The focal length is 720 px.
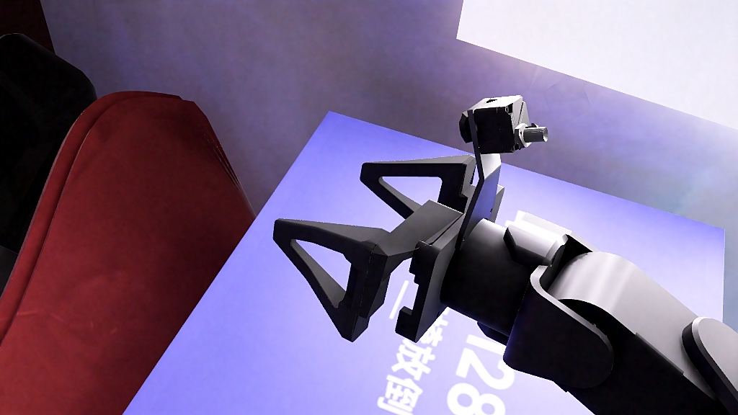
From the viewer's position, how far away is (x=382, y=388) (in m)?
0.653

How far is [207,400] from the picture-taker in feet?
2.073

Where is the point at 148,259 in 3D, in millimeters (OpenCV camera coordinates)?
(-320, 75, 1041)

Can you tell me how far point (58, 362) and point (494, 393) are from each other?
56.7 centimetres

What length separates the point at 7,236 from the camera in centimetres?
127.6

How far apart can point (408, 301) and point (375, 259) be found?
364mm

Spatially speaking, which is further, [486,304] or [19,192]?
[19,192]

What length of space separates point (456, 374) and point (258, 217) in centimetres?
27.6

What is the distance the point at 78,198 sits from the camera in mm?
978

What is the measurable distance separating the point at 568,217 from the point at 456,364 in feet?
0.810

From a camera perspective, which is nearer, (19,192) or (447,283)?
(447,283)

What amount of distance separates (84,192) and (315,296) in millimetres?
445

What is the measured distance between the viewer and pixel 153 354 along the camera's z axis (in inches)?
40.13

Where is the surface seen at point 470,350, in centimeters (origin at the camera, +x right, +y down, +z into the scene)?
(9.7, 13.7, 68.8)

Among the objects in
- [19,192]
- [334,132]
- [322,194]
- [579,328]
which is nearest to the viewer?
[579,328]

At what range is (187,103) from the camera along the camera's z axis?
1144 mm

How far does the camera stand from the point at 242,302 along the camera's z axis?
0.707 metres

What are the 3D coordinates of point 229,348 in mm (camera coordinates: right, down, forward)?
(-130, 132, 670)

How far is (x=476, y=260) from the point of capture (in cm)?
39.8

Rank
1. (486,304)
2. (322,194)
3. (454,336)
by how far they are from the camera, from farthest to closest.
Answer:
(322,194) → (454,336) → (486,304)

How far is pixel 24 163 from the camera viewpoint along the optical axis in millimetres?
1124

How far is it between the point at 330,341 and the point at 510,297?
0.325 meters

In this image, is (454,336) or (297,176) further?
(297,176)
